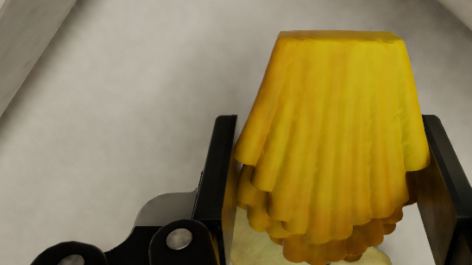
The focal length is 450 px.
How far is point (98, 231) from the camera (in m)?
0.27
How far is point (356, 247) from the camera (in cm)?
12.0
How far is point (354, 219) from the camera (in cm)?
11.2
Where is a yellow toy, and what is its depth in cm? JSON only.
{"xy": [346, 95], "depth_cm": 11.0}
